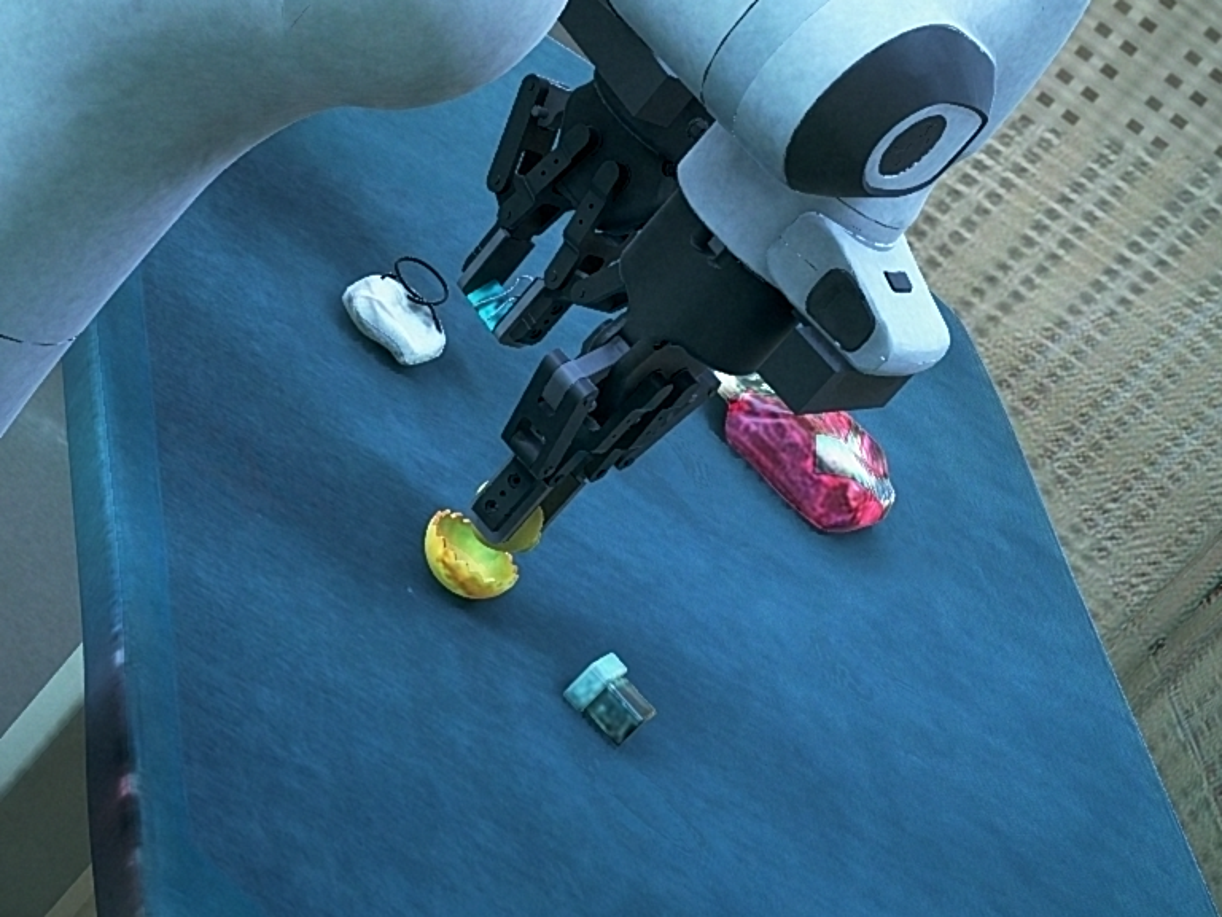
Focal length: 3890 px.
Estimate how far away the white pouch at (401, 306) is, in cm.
182.6
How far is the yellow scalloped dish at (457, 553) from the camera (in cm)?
165.0
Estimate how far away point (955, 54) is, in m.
1.469
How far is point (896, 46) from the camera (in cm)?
144.8
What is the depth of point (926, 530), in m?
2.133
